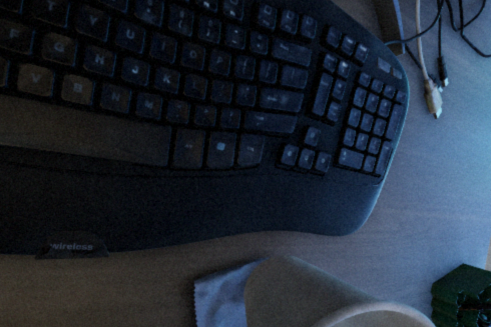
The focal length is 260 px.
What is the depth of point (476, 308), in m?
0.423
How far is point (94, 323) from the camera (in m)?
0.212
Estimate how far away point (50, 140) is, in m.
0.158
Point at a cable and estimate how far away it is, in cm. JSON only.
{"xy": [431, 98], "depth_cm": 38.5}
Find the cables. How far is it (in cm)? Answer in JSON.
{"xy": [461, 29], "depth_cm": 40.8}
